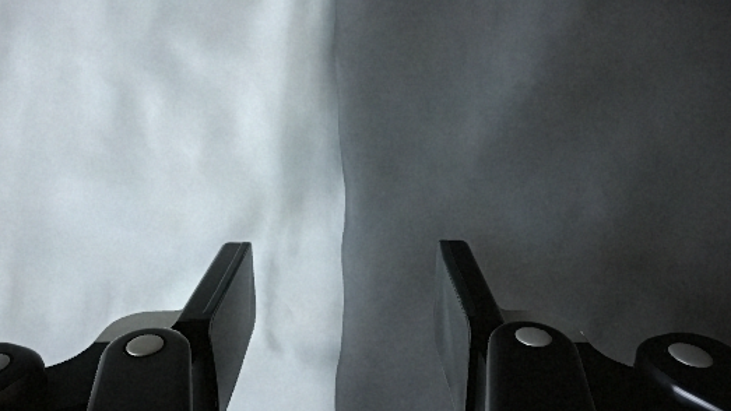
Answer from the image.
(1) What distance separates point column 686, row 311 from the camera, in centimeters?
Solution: 18.3 centimeters
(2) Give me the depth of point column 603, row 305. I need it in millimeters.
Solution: 182 millimeters
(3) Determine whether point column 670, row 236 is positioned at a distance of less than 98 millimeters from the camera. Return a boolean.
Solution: false
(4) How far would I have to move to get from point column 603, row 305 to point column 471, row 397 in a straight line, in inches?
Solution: 4.8 inches
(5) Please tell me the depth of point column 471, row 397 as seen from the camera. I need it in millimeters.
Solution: 81 millimeters
